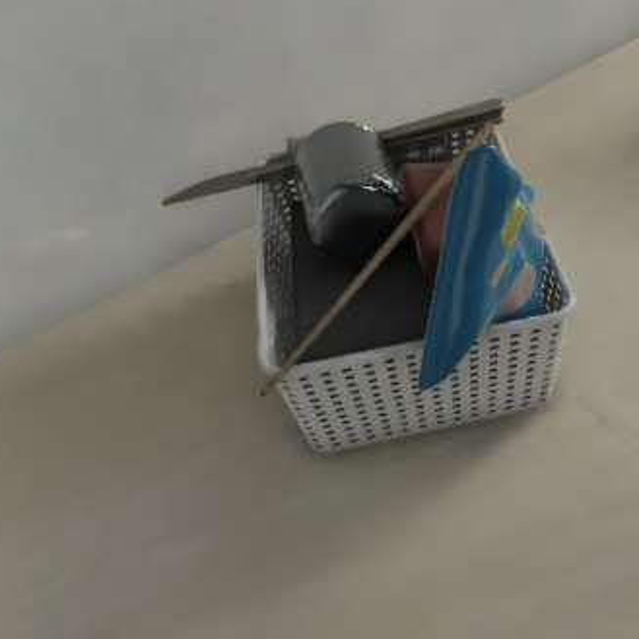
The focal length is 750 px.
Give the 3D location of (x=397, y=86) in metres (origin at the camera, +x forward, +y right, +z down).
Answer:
(0.628, 0.067, -0.202)

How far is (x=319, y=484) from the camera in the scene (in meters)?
0.452

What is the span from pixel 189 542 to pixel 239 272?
21.9 centimetres

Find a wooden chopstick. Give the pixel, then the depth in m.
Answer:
[325, 319], 0.407 m

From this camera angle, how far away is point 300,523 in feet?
1.437

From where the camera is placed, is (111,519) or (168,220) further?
(168,220)

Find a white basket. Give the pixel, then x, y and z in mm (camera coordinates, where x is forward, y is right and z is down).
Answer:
(391, 432), at (462, 45, 67)

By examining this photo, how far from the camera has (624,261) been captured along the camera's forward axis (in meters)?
0.532

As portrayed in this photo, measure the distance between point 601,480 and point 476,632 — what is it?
4.22 inches

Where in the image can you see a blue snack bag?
(502,232)

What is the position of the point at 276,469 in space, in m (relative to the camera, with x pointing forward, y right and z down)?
(0.466, -0.023, 0.087)

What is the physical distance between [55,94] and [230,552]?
302mm

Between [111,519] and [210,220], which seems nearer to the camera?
[111,519]

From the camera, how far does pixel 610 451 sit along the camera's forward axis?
16.63 inches

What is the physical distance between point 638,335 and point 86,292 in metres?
0.403

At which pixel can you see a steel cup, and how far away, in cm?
[336, 204], 43.8 cm

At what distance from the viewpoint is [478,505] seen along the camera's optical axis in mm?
420

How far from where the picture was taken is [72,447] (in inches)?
20.12

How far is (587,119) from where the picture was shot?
2.183 ft

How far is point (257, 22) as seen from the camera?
0.533 m

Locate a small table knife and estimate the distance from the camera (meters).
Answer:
(453, 115), 0.514 meters
